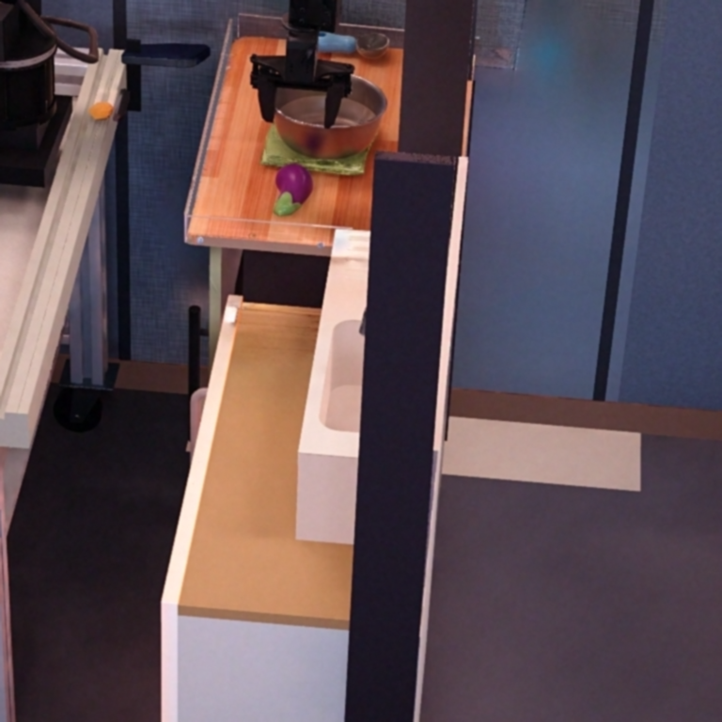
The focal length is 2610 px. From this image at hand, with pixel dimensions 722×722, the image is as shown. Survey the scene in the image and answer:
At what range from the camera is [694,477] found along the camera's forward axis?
3118 mm

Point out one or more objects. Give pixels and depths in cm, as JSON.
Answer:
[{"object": "kitchen furniture", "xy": [179, 564], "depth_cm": 228.0}, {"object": "purple brinjal", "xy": [296, 180], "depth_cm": 260.9}]

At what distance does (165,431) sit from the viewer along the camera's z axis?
10.317 ft

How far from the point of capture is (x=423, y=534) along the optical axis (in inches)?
84.81

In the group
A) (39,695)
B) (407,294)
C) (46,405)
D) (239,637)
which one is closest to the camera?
(407,294)

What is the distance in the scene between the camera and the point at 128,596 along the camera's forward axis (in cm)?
290.6

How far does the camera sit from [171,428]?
10.337 feet

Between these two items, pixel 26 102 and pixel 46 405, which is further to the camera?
pixel 46 405

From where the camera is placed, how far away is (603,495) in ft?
10.112

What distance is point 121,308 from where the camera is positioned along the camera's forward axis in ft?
10.361

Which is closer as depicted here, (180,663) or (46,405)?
(180,663)

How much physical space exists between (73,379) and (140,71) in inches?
16.63

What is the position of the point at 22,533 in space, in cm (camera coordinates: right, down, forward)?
(-38.7, 19.7, 298.4)

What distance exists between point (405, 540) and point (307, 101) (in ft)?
2.305

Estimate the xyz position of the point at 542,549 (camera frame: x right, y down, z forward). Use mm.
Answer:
(209, 216, 3000)

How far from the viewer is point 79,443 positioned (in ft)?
10.237

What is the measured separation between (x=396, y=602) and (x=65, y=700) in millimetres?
682

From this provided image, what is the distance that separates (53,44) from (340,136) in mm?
301
